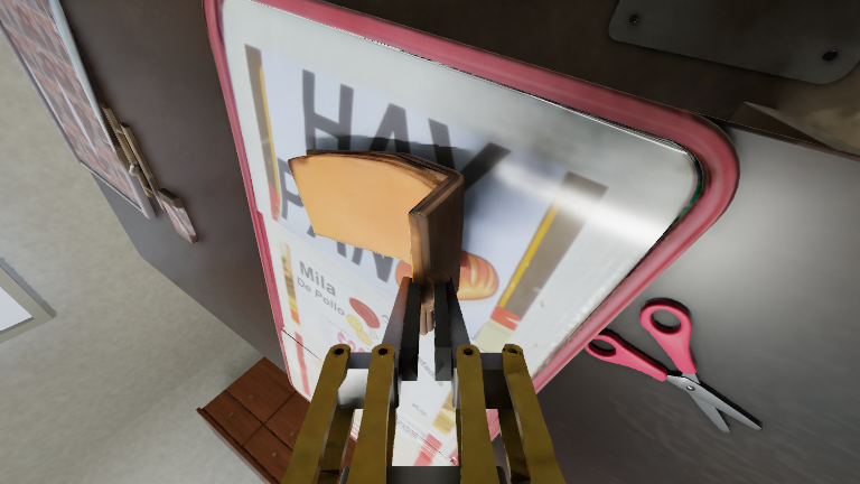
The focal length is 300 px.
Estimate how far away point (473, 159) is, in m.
0.229
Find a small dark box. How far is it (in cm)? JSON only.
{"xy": [180, 225], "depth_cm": 63.6}
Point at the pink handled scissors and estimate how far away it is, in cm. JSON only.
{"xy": [679, 340], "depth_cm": 22.0}
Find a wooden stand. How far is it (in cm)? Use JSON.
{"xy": [145, 167], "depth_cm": 59.5}
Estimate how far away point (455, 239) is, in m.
0.216
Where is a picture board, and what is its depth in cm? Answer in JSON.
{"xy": [37, 46], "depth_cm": 56.5}
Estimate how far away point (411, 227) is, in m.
0.176
